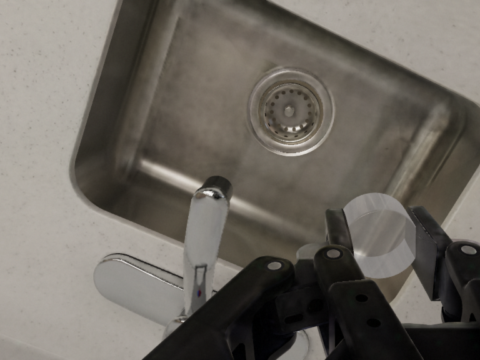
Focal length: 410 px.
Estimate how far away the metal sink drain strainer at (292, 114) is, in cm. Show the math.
Actual span ≈ 7.9 cm
Edge pixels: (269, 91), (311, 134)
Apparent span = sqrt((311 - 269)^2 + (134 - 91)^2) = 60 px
Depth = focal length * actual span / apparent span = 410 * 7.9 / 60 = 54.0 cm
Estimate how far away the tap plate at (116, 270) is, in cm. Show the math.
Actual span ≈ 5.8 cm
Edge pixels: (129, 310), (149, 263)
Apparent span = sqrt((149 - 129)^2 + (310 - 263)^2) = 51 px
Depth = focal length * actual span / apparent span = 410 * 5.8 / 51 = 46.6 cm
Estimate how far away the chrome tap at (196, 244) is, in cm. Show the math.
Actual span ≈ 2.5 cm
Edge pixels: (184, 242), (219, 249)
Apparent span = sqrt((219 - 184)^2 + (249 - 242)^2) = 36 px
Depth = focal length * actual span / apparent span = 410 * 2.5 / 36 = 28.5 cm
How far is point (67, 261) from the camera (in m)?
0.450
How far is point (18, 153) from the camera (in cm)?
41.3
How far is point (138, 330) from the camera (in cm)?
47.5
